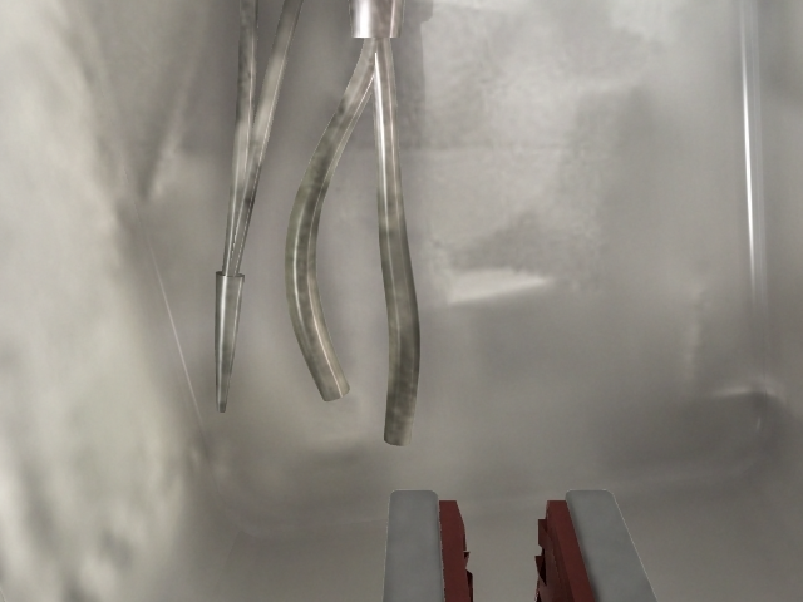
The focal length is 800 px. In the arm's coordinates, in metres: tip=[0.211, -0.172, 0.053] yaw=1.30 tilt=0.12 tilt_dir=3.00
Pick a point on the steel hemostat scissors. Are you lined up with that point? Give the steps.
Steel hemostat scissors: pixel (247, 143)
Spot straight below the gripper: (449, 257)
Error right in the image ≈ -0.052 m
Error up in the image ≈ 0.031 m
Image right, in the arm's axes = (cos(yaw), sin(yaw)) = (cos(1.30), sin(1.30)) = (0.267, 0.964)
Image up, in the arm's axes = (-sin(yaw), cos(yaw)) = (-0.964, 0.267)
Move = error right × image right + error up × image up = -0.052 × (0.267, 0.964) + 0.031 × (-0.964, 0.267) = (-0.044, -0.042) m
New position = tip + move = (0.211, -0.172) + (-0.044, -0.042) = (0.167, -0.214) m
Length of the move = √((-0.044)² + (-0.042)²) = 0.061 m
Lined up (within 0.02 m)? 0.061 ≥ 0.02, so no
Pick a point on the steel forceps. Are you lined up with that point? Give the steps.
Steel forceps: pixel (365, 13)
Spot straight below the gripper: (449, 257)
Error right in the image ≈ -0.022 m
Error up in the image ≈ 0.063 m
Image right, in the arm's axes = (cos(yaw), sin(yaw)) = (cos(1.30), sin(1.30)) = (0.267, 0.964)
Image up, in the arm's axes = (-sin(yaw), cos(yaw)) = (-0.964, 0.267)
Move = error right × image right + error up × image up = -0.022 × (0.267, 0.964) + 0.063 × (-0.964, 0.267) = (-0.067, -0.004) m
New position = tip + move = (0.211, -0.172) + (-0.067, -0.004) = (0.144, -0.176) m
Length of the move = √((-0.067)² + (-0.004)²) = 0.067 m
Lined up (within 0.02 m)? 0.067 ≥ 0.02, so no
